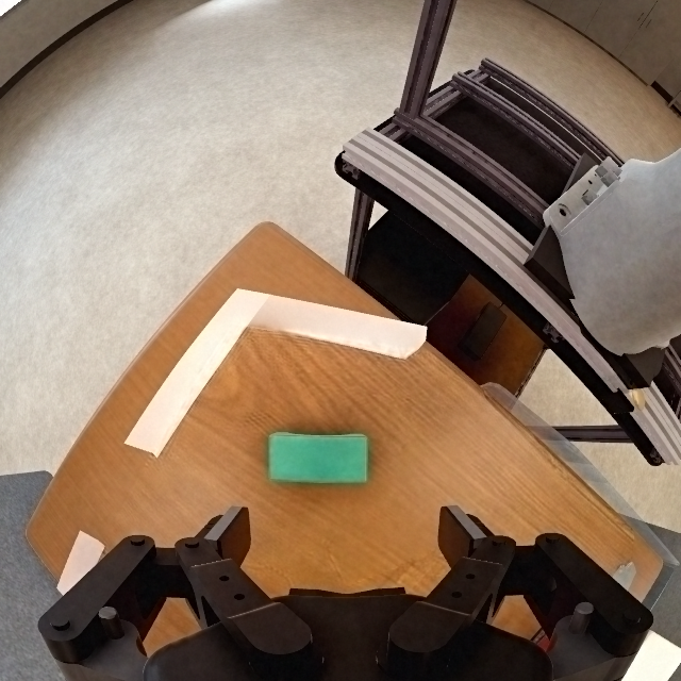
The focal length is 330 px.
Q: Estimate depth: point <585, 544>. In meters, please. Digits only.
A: 0.203
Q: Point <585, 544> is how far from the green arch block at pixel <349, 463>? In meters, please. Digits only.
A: 0.246
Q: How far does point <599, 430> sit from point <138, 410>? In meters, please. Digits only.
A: 0.568
